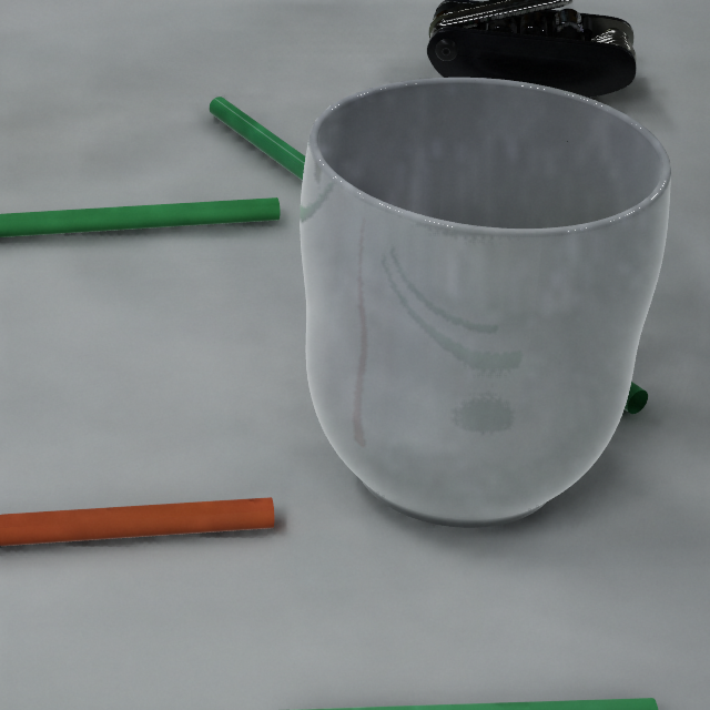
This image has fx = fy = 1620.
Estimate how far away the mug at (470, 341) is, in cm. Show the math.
Actual size ≈ 12.3 cm
Opposite edges: (452, 526), (497, 78)
Size in pixels = √((497 − 452)² + (526 − 78)²) = 450 px
Depth = focal length × actual size / size in pixels = 1620 × 12.3 / 450 = 44.3 cm
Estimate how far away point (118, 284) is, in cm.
53.3
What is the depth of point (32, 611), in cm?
39.3
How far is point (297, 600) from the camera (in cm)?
40.2
